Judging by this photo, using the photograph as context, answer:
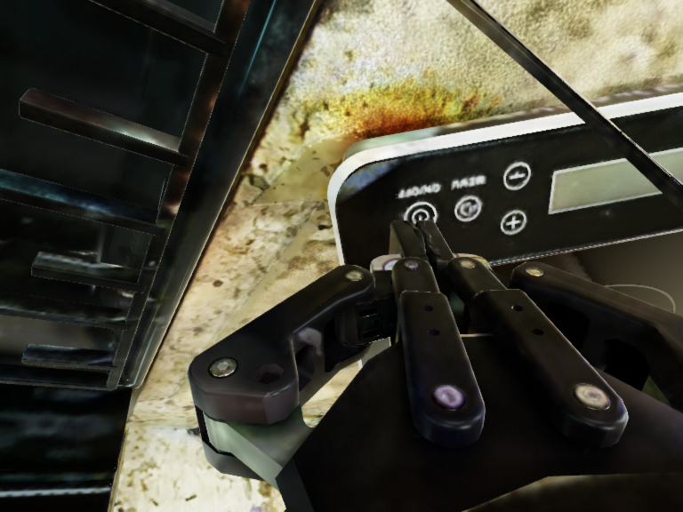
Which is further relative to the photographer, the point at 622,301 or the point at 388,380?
the point at 622,301

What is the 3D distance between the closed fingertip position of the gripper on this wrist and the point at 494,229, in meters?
0.06

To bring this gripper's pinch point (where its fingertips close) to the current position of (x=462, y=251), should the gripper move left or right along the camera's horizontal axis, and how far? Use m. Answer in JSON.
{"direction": "right", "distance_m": 0.034}

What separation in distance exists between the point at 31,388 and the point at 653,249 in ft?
1.53

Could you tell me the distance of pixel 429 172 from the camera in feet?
0.62

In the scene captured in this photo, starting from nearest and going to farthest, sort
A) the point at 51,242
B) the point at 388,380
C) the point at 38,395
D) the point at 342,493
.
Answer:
the point at 342,493, the point at 388,380, the point at 51,242, the point at 38,395

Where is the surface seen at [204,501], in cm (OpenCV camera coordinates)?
(-15.7, 28.1, 46.2)

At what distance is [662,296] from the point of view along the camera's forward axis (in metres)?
0.28

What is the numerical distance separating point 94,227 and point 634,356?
0.31 metres

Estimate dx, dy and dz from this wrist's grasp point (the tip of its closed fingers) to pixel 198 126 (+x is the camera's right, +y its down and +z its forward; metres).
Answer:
(-0.090, -0.049, 0.001)

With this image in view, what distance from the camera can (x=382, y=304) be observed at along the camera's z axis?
0.386ft

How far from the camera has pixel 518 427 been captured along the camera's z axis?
0.07 metres

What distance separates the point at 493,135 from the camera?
7.28 inches

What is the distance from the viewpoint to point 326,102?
0.20 m

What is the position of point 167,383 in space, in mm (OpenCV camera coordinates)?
(-174, 127, 403)

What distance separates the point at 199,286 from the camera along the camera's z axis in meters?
0.29

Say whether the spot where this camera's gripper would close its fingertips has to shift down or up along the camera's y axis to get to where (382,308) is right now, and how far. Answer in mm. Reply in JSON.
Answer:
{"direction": "down", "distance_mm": 21}

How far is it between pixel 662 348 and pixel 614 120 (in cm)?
13.6

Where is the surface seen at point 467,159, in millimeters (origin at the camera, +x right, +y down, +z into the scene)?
(58, -45, 187)

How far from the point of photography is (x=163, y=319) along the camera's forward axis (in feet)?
0.98

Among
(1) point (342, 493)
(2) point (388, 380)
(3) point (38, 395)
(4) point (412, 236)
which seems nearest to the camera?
(1) point (342, 493)

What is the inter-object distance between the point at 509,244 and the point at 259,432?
17.5cm

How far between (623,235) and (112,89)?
0.940 feet

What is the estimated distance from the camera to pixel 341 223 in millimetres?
197

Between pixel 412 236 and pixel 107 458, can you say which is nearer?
pixel 412 236

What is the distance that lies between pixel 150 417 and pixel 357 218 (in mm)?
401
